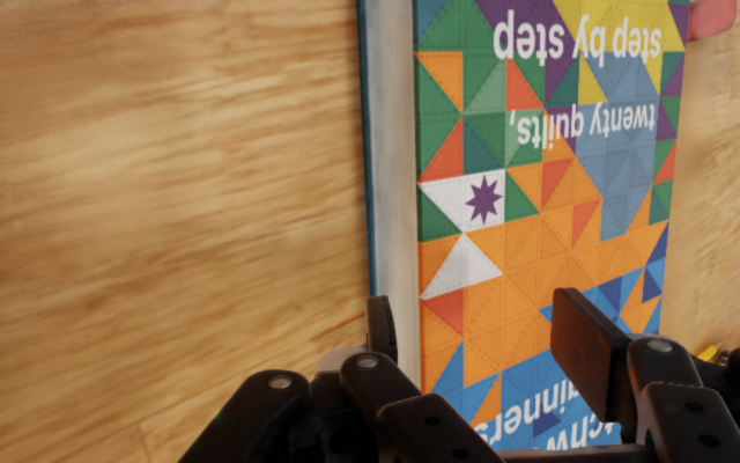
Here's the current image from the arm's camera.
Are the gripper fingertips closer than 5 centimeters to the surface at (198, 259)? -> no
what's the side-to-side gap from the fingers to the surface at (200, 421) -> Looks like 8.5 centimeters left.
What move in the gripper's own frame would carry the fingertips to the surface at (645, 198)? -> It needs 10.0 centimeters right, 1.8 centimeters up and 9.1 centimeters forward.
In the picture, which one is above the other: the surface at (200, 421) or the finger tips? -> In the picture, the finger tips are above the surface at (200, 421).
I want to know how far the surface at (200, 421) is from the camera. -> Around 18.1 centimeters.
